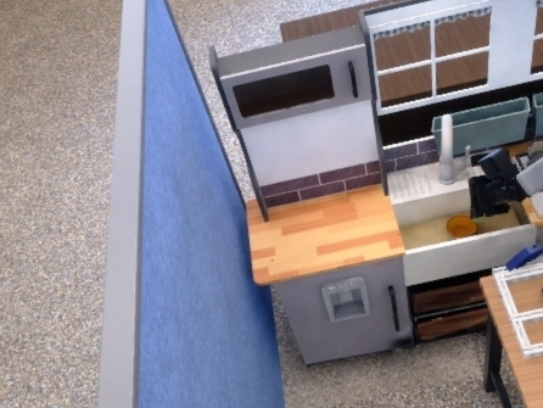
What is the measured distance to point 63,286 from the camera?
2553 millimetres

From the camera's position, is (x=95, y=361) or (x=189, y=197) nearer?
(x=189, y=197)

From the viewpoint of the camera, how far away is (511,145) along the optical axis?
1.83 metres

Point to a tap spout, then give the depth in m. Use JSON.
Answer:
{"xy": [446, 169], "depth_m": 1.603}

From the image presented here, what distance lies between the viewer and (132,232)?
37.10 inches

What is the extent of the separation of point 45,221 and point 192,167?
5.115 feet

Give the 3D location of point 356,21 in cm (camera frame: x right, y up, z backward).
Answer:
(26.1, 56.0, -209.1)

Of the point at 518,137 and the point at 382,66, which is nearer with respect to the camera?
the point at 518,137

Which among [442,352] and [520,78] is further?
[442,352]

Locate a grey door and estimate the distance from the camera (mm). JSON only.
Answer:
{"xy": [328, 314], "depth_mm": 1871}

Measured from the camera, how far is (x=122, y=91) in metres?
1.15

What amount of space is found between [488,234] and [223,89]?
750 mm

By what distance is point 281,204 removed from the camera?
6.112 feet

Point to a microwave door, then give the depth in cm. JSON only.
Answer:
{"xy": [281, 89], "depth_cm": 152.0}

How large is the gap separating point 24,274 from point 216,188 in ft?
4.26

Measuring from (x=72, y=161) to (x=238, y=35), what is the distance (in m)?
1.01

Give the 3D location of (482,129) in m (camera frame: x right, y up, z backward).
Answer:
(0.543, 0.191, -1.722)

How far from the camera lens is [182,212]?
125.1 centimetres

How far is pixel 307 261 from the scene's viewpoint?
1.73 meters

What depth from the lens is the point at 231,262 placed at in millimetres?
1656
